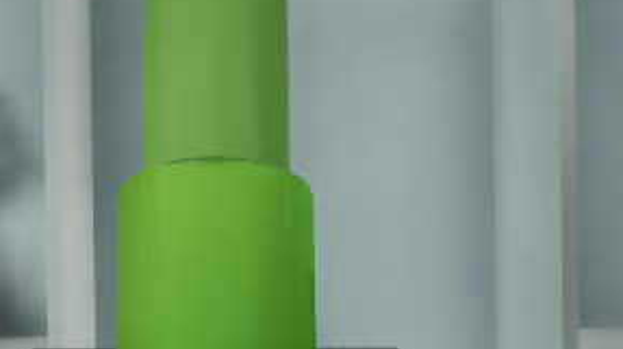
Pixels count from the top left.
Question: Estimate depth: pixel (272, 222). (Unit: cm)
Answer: 11.9 cm.

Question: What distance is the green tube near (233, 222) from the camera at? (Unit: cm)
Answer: 11.7 cm.

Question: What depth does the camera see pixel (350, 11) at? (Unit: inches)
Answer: 8.3 in.

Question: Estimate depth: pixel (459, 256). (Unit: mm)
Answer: 210 mm.

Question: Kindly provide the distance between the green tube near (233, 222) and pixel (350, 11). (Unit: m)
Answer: 0.097 m.

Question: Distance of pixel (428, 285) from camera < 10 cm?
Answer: No.

